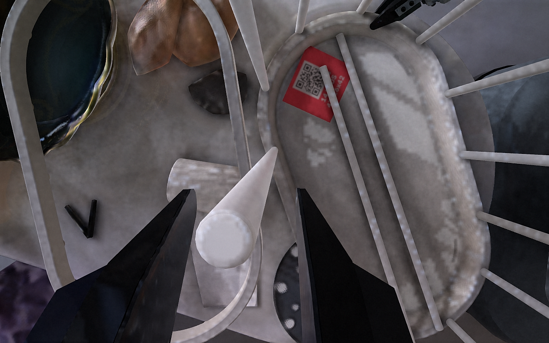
Estimate the distance from the camera to the spot at (498, 280). Give it in mm. 416
Estimate the distance that separates the spot at (232, 89) and the spot at (463, 293). Give it in mm. 400
Given the spot at (232, 89) and the spot at (381, 131), return the one closer to the camera. spot at (232, 89)
What's the camera depth reading for the spot at (209, 79)? Give it in mm. 444
Along the viewing direction, how far away is the spot at (19, 304)? Give it in mm. 444
How far back from the lens is the spot at (463, 293)? Give it in mm. 458
